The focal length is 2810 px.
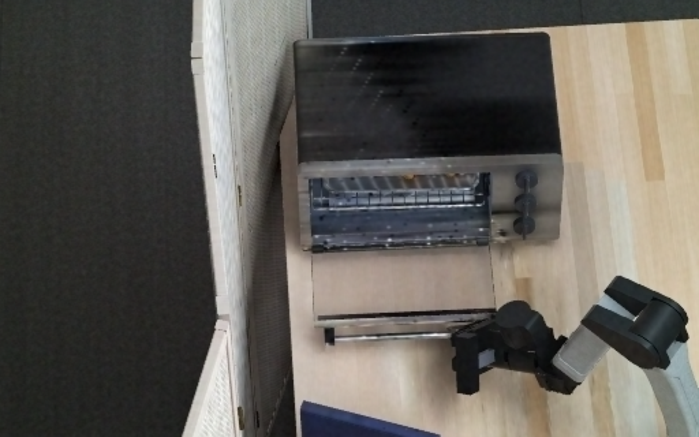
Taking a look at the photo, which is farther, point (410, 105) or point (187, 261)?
point (187, 261)

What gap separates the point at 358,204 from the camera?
4.537 meters

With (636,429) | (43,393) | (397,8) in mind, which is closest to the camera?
(636,429)

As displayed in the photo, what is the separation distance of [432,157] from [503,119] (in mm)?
135

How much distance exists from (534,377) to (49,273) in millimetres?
1374

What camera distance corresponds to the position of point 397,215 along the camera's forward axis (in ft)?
14.966

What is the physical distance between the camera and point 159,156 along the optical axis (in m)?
5.630

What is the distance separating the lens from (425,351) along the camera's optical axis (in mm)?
4456

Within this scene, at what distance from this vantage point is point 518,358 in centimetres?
428.5

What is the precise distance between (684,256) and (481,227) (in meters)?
0.333

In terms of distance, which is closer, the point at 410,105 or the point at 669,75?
the point at 410,105

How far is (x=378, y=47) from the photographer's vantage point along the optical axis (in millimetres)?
4522

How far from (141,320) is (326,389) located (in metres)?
1.063

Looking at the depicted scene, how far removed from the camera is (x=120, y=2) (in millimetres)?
5851

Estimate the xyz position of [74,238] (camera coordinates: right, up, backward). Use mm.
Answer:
(-540, -39, -5523)

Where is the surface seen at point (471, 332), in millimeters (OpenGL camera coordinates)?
(188, -175, -4317)

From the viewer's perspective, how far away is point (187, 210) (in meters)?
5.556
